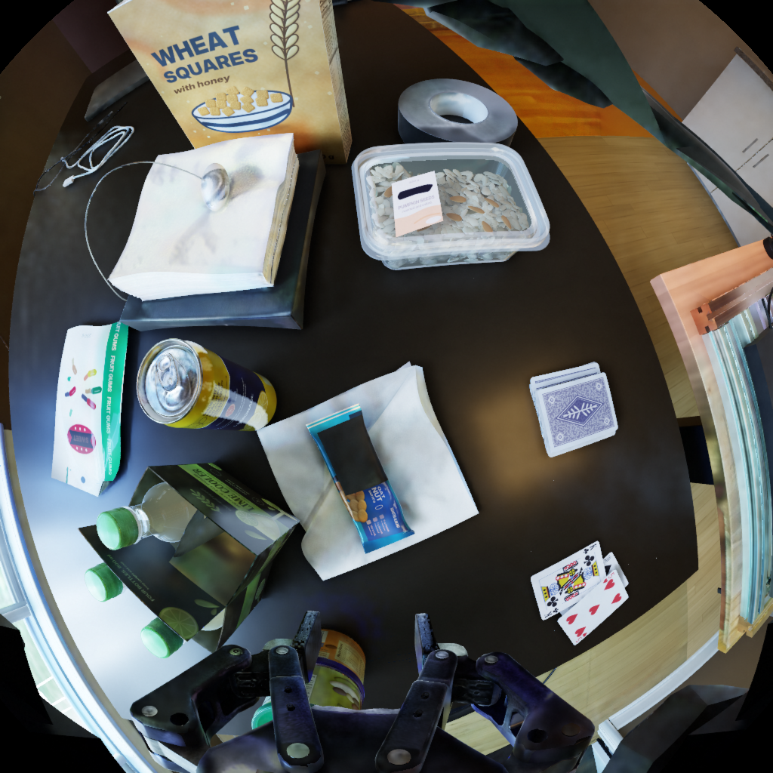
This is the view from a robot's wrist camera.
**Question:** Tell me the sideways distance I'd have to cover to line up with the black slab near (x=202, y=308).
**Answer:** 177 mm left

**Question:** How far ahead of the fingertips, along the approach axis, is point (x=146, y=412)?
**Answer:** 17 mm

**Question:** Which direction, left or right, aligns the end effector with point (x=226, y=145)?
**Answer:** Left

**Question:** Robot, how far forward along the approach axis is the black slab from your fingertips?
**Answer:** 130 mm

**Question:** How far forward until the jaws are level with point (x=189, y=245)?
**Answer:** 75 mm

**Question:** For alignment with point (x=146, y=412), would you move the gripper left or right?
**Answer:** Left

**Question:** I need the approach-axis distance from the fingertips to point (x=226, y=145).
**Answer:** 68 mm

**Question:** How far to the side of the end effector does point (x=189, y=245) lie?
**Answer:** 171 mm left

